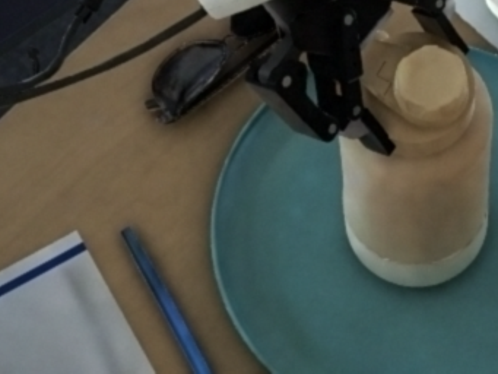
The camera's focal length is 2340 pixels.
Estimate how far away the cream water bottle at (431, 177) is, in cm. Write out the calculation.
True size ≈ 8.9 cm
Edges: (343, 183), (489, 174)
Size in the image = √((489 - 343)² + (183 - 174)²) = 146 px
Distance from the camera = focal length · true size / size in the image = 2340 · 8.9 / 146 = 142.6 cm
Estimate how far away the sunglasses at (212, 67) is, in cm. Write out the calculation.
True size ≈ 4.0 cm
Edges: (192, 40), (226, 85)
Size in the image = √((226 - 192)² + (85 - 40)²) = 56 px
Distance from the camera = focal length · true size / size in the image = 2340 · 4.0 / 56 = 167.1 cm
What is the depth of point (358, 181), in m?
1.382
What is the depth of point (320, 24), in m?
1.265
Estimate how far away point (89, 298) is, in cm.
151.4
